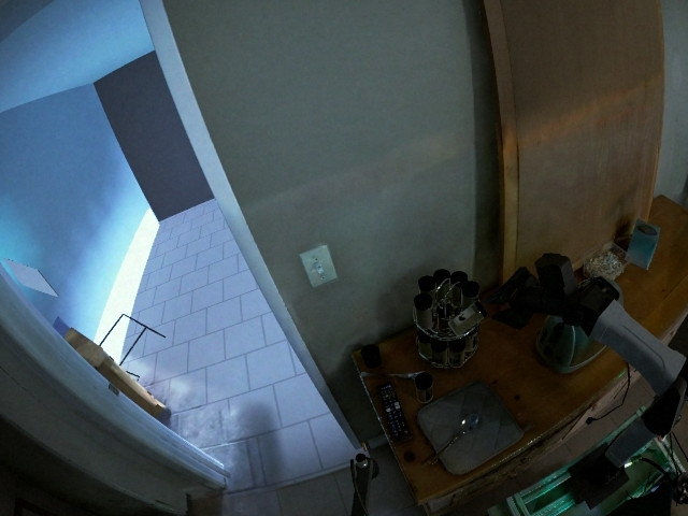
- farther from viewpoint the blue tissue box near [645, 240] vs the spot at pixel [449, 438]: blue tissue box near [645, 240]
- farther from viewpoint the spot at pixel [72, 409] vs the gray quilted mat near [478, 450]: spot at pixel [72, 409]
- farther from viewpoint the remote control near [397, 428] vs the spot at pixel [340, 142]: remote control near [397, 428]
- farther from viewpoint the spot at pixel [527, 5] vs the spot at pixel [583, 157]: spot at pixel [583, 157]
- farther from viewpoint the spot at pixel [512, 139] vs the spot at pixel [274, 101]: spot at pixel [512, 139]
